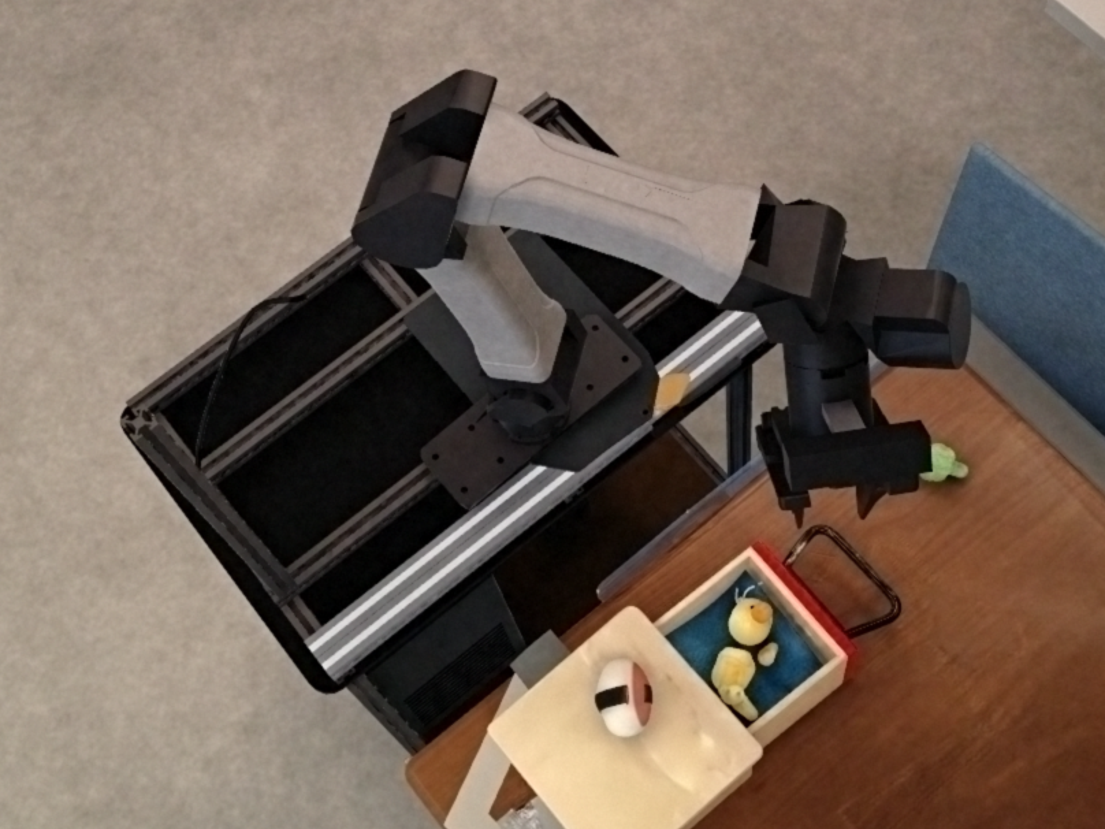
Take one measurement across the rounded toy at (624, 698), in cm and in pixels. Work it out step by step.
Physical span: about 5.4 cm
Opposite edges: (607, 663), (641, 730)
Span in the image = sqrt((641 - 607)^2 + (730 - 663)^2) = 75 px
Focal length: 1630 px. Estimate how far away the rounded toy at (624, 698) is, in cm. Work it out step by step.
Depth = focal length * physical span / span in the image = 1630 * 5.4 / 75 = 117.4 cm
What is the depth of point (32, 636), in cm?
211.7
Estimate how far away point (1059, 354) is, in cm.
139.7
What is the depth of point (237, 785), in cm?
200.5
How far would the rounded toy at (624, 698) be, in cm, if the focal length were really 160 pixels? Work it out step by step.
Depth = focal length * physical span / span in the image = 160 * 5.4 / 75 = 11.5 cm
